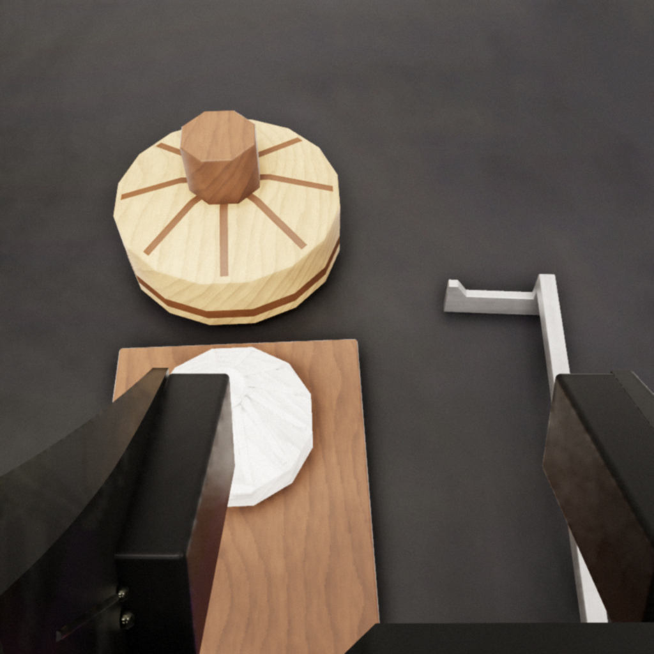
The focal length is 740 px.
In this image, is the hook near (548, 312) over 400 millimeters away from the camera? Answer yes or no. No
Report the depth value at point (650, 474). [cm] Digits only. 9.9
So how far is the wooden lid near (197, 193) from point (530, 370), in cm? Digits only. 11.8
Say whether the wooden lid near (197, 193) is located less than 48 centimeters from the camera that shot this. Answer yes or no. Yes
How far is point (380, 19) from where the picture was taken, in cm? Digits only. 34.0
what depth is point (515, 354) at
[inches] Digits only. 9.4
